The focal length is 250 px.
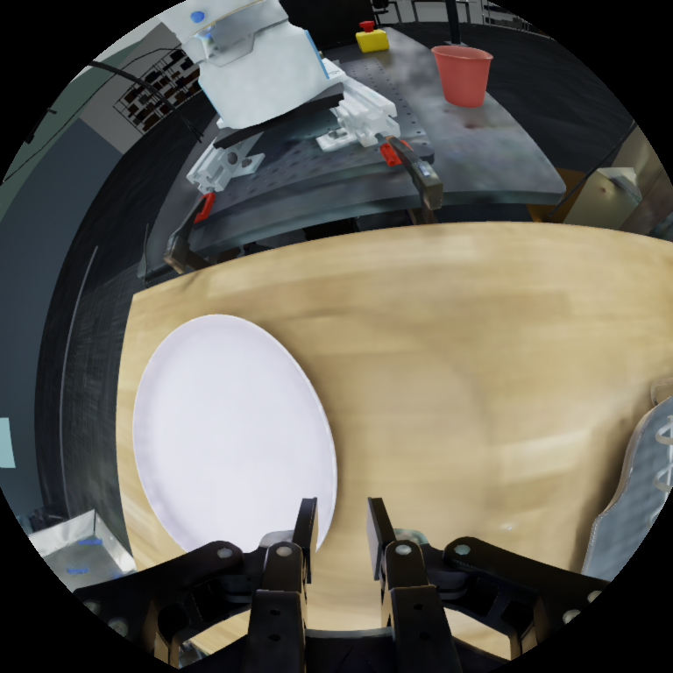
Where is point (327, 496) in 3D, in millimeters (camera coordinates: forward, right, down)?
(155, -7, 113)

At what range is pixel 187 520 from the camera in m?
0.184

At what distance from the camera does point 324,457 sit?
16.4 centimetres

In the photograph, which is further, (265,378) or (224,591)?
(265,378)

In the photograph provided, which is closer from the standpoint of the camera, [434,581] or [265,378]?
[434,581]

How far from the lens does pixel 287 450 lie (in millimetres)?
173

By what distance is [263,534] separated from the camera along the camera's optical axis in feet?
0.528

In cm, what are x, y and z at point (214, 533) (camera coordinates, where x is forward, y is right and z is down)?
(17.3, -11.8, 19.0)

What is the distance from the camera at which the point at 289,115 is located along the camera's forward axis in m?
0.206

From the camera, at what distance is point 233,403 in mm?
197

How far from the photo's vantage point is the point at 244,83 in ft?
0.513

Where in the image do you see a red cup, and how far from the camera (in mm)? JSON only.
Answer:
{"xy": [458, 78], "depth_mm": 169}

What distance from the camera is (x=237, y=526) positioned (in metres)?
0.169

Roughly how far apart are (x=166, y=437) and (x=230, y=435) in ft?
0.322

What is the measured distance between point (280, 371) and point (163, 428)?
0.165 metres

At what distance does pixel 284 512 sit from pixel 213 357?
0.488 feet

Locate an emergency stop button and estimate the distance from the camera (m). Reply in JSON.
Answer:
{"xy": [366, 50], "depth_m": 0.344}

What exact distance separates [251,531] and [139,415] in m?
0.180

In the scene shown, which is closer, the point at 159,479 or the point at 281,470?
the point at 281,470
